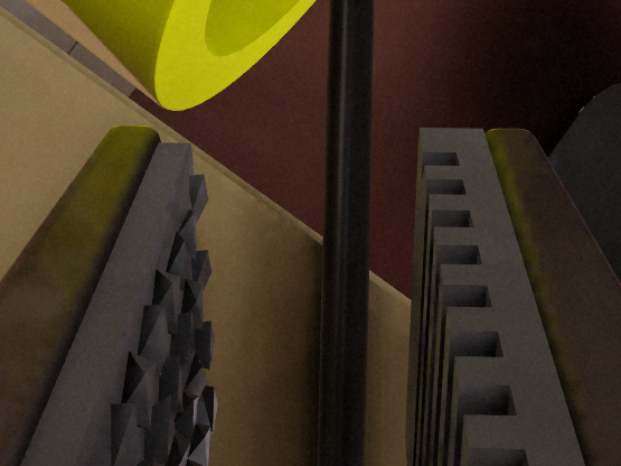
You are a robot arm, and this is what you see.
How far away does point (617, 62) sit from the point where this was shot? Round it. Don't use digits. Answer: one hundred five centimetres
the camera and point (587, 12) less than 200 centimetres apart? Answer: yes
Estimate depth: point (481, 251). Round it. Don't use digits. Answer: five centimetres
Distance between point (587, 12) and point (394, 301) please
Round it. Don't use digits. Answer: one hundred centimetres
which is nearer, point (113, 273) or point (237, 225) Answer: point (113, 273)
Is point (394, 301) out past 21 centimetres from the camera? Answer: no
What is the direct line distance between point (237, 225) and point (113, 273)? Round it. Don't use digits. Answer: six centimetres
